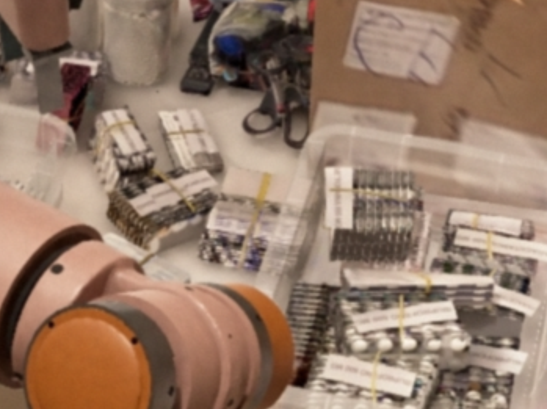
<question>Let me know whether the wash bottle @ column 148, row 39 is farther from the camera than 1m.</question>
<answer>Yes</answer>
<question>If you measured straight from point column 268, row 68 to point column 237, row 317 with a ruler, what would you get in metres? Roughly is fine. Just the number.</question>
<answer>1.0</answer>
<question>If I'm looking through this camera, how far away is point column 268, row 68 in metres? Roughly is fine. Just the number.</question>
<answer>2.0</answer>
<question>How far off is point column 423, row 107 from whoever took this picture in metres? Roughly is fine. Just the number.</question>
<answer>1.9</answer>
